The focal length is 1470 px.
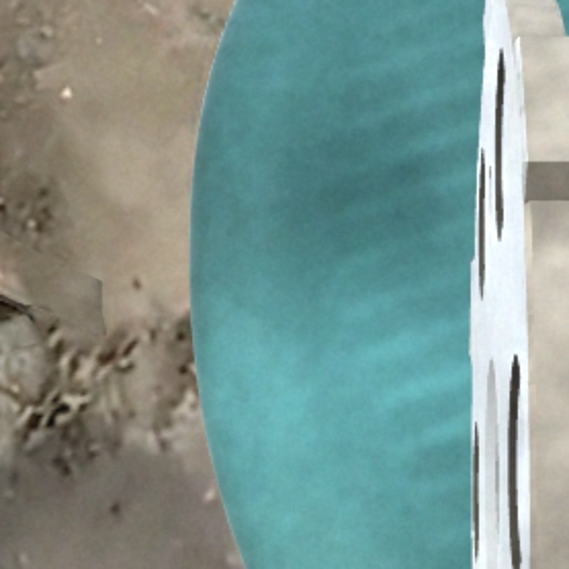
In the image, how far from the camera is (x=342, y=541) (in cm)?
35.5

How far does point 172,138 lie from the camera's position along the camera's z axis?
0.83 metres

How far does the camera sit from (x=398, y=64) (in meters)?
0.40

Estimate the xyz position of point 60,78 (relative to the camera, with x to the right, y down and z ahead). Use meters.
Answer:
(-0.126, -0.116, 0.852)

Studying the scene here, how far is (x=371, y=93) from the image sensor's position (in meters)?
0.39

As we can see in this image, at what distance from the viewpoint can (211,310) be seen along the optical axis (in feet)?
1.27

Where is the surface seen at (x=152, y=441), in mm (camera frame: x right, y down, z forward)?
(-69, 82, 779)

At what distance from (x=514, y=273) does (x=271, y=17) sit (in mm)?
276

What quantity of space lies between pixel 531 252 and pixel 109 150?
2.364 ft

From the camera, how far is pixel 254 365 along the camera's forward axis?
37.4cm

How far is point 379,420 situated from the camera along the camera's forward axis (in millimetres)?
364

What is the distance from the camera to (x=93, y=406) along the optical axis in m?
0.79

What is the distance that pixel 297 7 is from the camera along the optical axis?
1.328 feet

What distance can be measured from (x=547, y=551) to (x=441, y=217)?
263 millimetres

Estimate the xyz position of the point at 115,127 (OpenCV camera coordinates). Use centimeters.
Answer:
(-9.4, -8.7, 84.0)

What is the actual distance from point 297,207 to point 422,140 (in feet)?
0.12
